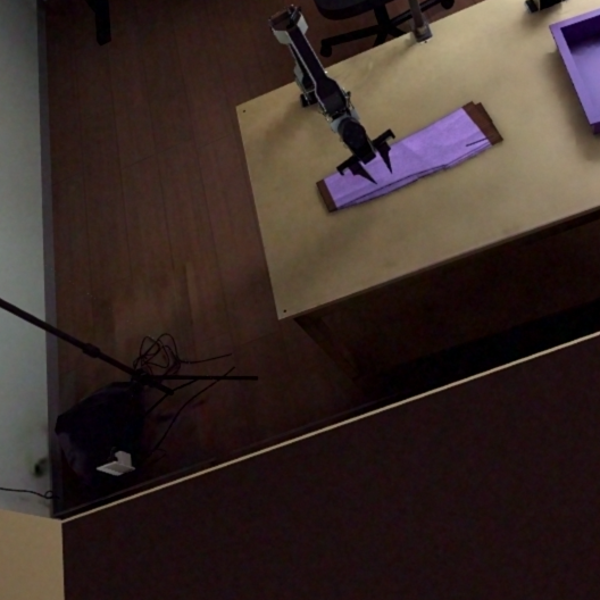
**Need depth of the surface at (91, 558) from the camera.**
2.51 m

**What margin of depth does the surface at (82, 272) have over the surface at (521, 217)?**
1.51 m

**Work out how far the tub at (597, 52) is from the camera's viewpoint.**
1.71 m

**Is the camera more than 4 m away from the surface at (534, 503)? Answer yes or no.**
no

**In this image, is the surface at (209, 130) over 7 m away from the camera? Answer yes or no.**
no

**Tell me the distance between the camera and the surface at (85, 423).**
2.49 m

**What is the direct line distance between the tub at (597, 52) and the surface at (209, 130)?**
1.93 m

